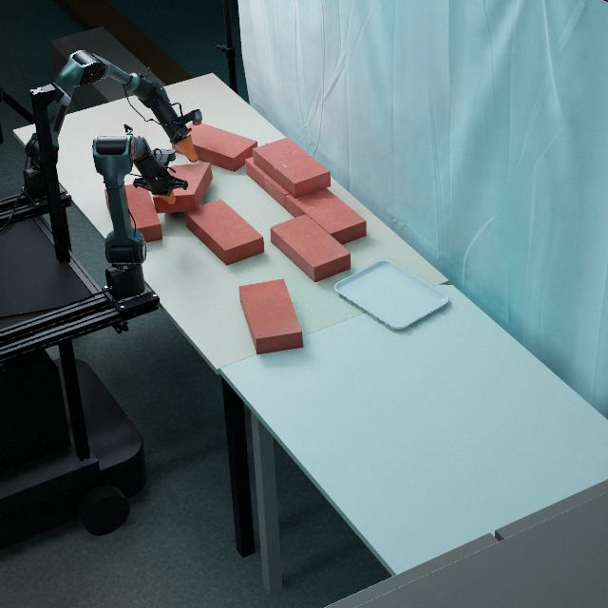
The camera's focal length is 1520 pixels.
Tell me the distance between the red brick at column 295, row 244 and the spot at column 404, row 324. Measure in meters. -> 0.42 metres.
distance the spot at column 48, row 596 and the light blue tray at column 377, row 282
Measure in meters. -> 1.25 metres.
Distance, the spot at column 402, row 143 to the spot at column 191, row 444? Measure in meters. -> 1.20 metres.
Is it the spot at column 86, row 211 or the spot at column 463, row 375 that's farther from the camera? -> The spot at column 86, row 211.
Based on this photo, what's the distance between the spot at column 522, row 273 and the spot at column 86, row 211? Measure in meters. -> 1.32 metres.
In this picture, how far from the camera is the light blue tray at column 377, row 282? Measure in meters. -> 4.03 metres.
